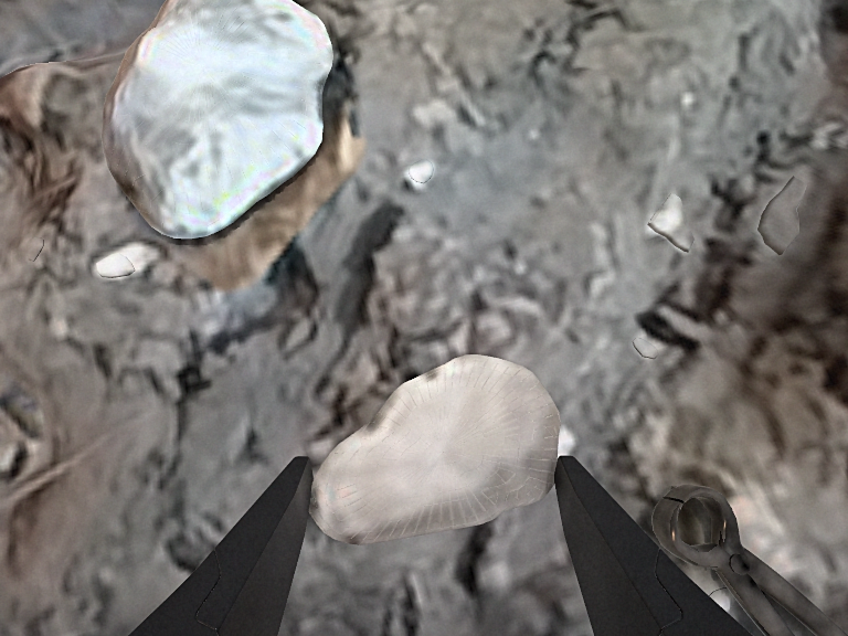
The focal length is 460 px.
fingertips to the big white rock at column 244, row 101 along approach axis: 13.6 centimeters
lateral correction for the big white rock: Left
